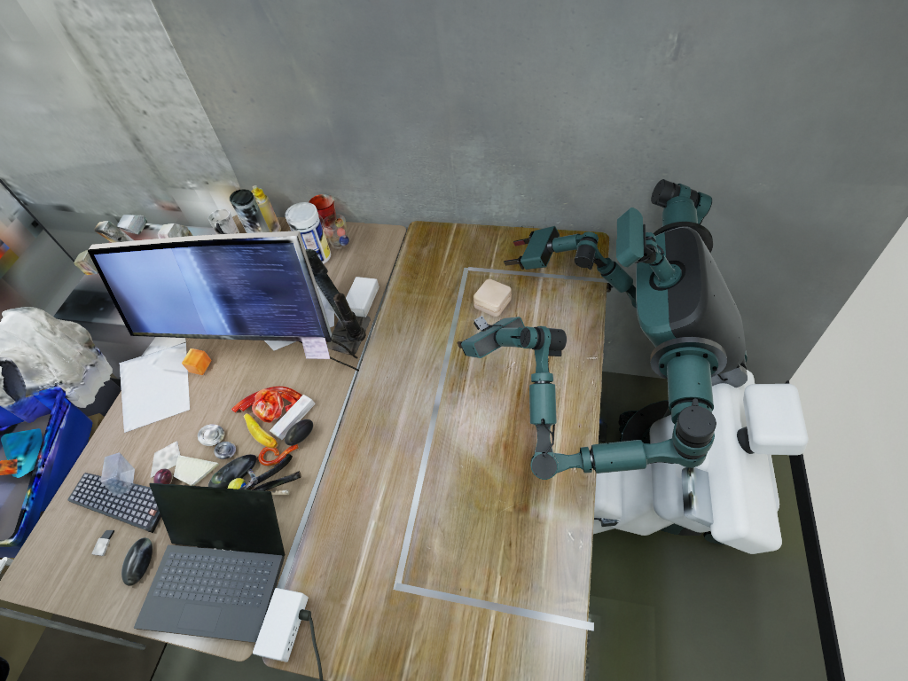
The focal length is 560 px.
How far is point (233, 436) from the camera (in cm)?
167.2
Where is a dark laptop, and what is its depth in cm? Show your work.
Position in the image: (248, 584)
Opposite edges: (204, 637), (220, 487)
Apparent size = √((220 - 204)² + (637 - 487)²) = 151 px
Actual size ≈ 35.4 cm
Depth = focal length · actual size / apparent size = 560 · 35.4 / 151 = 131.3 cm
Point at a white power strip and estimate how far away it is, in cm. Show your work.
Position in the image: (270, 647)
Opposite edges: (264, 619), (297, 630)
Apparent size = √((297 - 264)² + (630 - 619)²) = 35 px
Actual size ≈ 8.0 cm
Depth = focal length · actual size / apparent size = 560 · 8.0 / 35 = 128.0 cm
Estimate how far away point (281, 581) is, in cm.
141.4
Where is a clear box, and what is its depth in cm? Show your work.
Position in the image: (116, 475)
Opposite edges: (103, 460), (129, 486)
Apparent size = √((129 - 103)² + (486 - 460)²) = 37 px
Actual size ≈ 9.9 cm
Depth = focal length · actual size / apparent size = 560 · 9.9 / 37 = 149.8 cm
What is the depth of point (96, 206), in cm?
246.0
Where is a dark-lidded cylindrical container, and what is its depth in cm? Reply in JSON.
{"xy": [250, 213], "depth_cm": 201.4}
